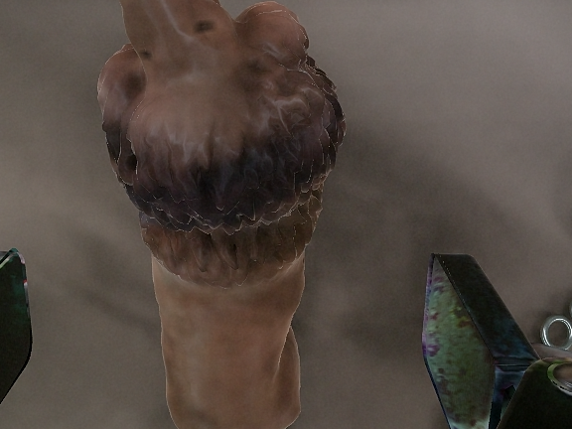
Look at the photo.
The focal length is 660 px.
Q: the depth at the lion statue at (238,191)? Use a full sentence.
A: Along the camera's viewing axis, the lion statue at (238,191) is 79 mm out.
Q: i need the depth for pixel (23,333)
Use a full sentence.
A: From the lens, pixel (23,333) is about 119 mm away.
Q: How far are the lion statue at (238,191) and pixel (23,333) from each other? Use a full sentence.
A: The direct distance between the lion statue at (238,191) and pixel (23,333) works out to 63 mm.
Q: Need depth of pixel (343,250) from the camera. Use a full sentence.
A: From the viewpoint of this photo, pixel (343,250) is 164 mm away.
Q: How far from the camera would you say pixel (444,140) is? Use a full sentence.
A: The range from the camera to pixel (444,140) is 154 mm.
